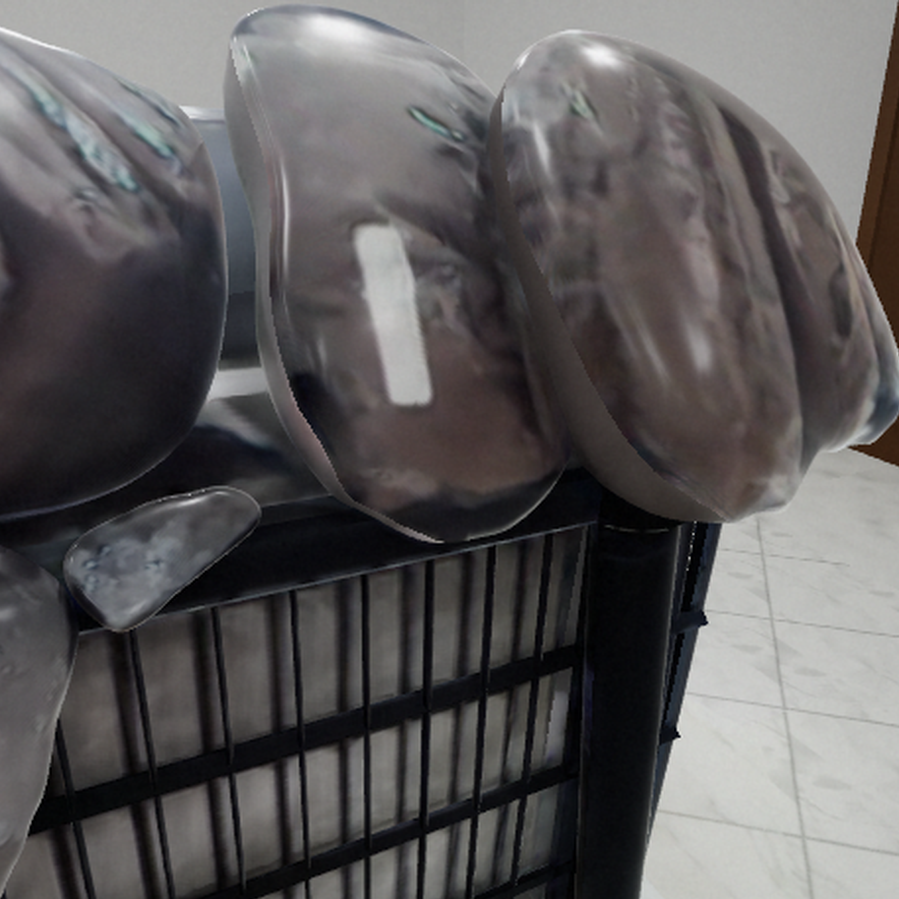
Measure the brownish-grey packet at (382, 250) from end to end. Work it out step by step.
True size ≈ 14.0 cm
Opposite edges: (328, 6), (448, 542)
Apparent size = √((448 − 328)² + (542 − 6)²) = 549 px
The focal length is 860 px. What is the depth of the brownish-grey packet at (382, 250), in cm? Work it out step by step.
Depth = focal length × true size / apparent size = 860 × 14.0 / 549 = 21.9 cm
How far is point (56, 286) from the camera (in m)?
0.174
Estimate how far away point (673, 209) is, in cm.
20.7
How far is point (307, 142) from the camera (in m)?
0.204
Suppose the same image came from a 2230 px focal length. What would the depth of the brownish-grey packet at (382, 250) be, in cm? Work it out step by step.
Depth = focal length × true size / apparent size = 2230 × 14.0 / 549 = 56.9 cm
